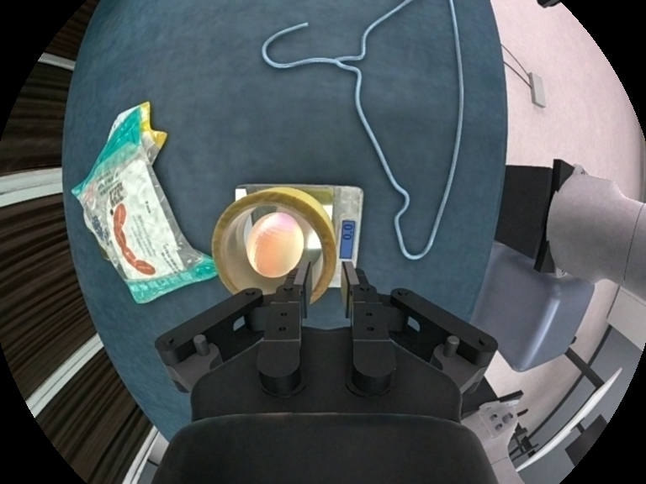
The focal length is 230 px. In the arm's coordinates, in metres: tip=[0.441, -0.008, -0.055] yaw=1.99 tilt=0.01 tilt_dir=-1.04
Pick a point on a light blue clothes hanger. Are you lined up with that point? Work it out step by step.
Light blue clothes hanger: pixel (379, 20)
Where the gripper would land: (326, 264)
Gap right in the picture ≈ 0.060 m
Gap up in the picture ≈ 0.249 m
Picture right, in the arm's axes = (cos(yaw), sin(yaw)) = (cos(1.99), sin(1.99)) = (-0.407, 0.913)
Picture up, in the arm's axes = (-sin(yaw), cos(yaw)) = (-0.913, -0.407)
Move = gap right × picture right + gap up × picture up = 0.060 × (-0.407, 0.913) + 0.249 × (-0.913, -0.407) = (-0.252, -0.047) m
Target = tip + move = (0.441, -0.008) + (-0.252, -0.047) = (0.189, -0.055) m
Distance to move = √((-0.252)² + (-0.047)²) = 0.256 m
Lined up (within 0.02 m)? 0.256 ≥ 0.02, so no
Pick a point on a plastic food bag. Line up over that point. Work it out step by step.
Plastic food bag: pixel (153, 148)
Where the gripper would land: (326, 264)
Gap right in the picture ≈ -0.202 m
Gap up in the picture ≈ 0.115 m
Picture right, in the arm's axes = (cos(yaw), sin(yaw)) = (cos(1.99), sin(1.99)) = (-0.407, 0.913)
Picture up, in the arm's axes = (-sin(yaw), cos(yaw)) = (-0.913, -0.407)
Move = gap right × picture right + gap up × picture up = -0.202 × (-0.407, 0.913) + 0.115 × (-0.913, -0.407) = (-0.023, -0.231) m
Target = tip + move = (0.441, -0.008) + (-0.023, -0.231) = (0.418, -0.239) m
Distance to move = √((-0.023)² + (-0.231)²) = 0.232 m
Lined up before moving (within 0.02 m)? 0.232 ≥ 0.02, so no
